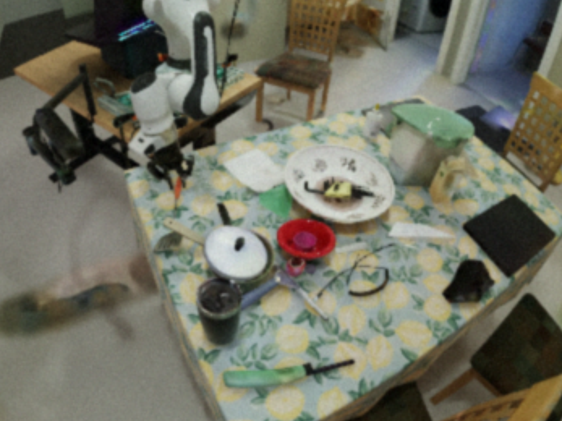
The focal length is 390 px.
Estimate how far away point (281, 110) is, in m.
2.871
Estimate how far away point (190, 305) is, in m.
0.871
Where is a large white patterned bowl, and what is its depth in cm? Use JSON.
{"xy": [315, 157], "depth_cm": 120.4}
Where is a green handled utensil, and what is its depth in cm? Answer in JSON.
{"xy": [279, 374], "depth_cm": 72.4}
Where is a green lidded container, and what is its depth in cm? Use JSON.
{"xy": [438, 127], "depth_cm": 101.0}
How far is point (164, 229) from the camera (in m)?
1.042
